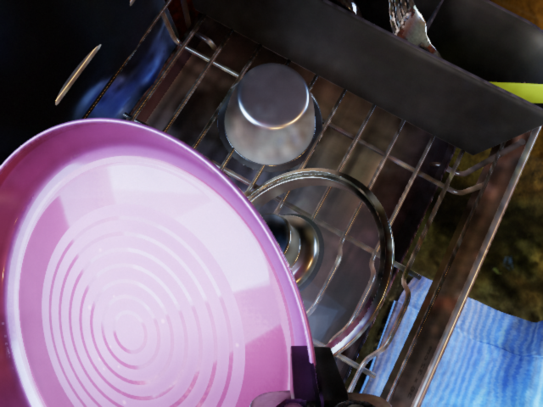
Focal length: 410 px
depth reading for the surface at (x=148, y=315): 18 cm
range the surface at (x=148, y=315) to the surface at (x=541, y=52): 31 cm
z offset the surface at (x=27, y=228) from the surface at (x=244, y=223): 5 cm
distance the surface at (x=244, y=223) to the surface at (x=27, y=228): 12 cm
